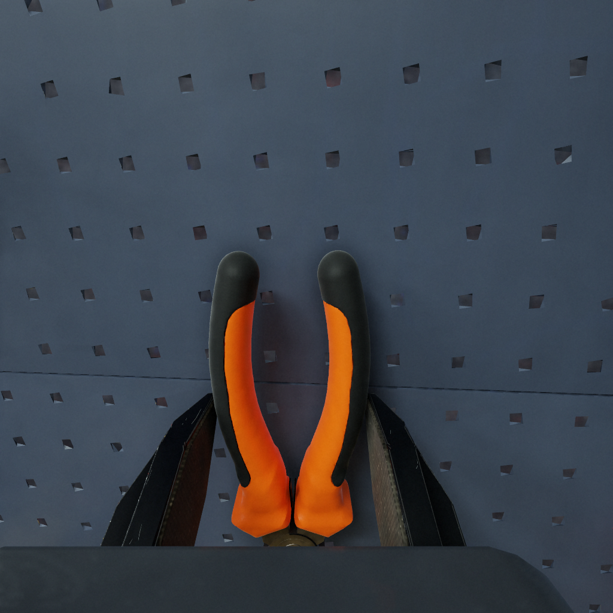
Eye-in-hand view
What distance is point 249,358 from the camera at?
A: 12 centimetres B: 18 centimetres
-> A
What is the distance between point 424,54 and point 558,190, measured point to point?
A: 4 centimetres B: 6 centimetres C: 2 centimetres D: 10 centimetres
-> B
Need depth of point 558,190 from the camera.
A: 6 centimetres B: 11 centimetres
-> B
